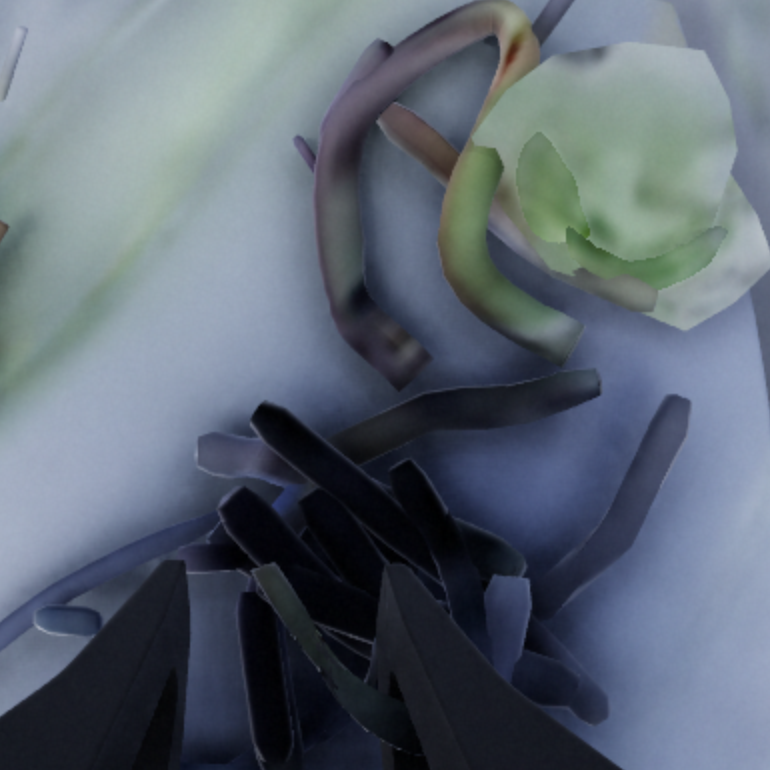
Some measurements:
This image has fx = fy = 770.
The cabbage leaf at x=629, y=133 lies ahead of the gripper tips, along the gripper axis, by 59 millimeters.
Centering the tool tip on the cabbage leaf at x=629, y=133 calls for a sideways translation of 65 millimeters to the right.
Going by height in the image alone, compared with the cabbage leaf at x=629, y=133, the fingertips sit lower.
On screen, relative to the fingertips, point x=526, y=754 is lower.
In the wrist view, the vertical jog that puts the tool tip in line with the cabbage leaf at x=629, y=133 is 54 millimeters up.
